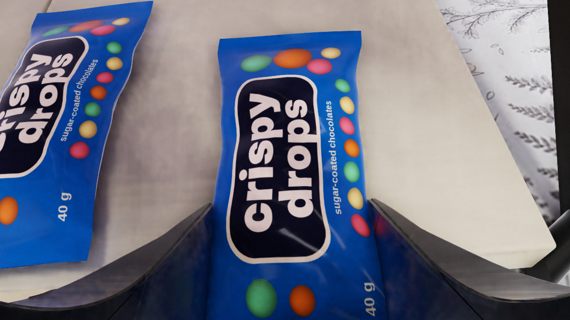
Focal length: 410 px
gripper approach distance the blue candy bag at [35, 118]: 1.4 inches
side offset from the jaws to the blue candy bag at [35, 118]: 4.0 inches to the left
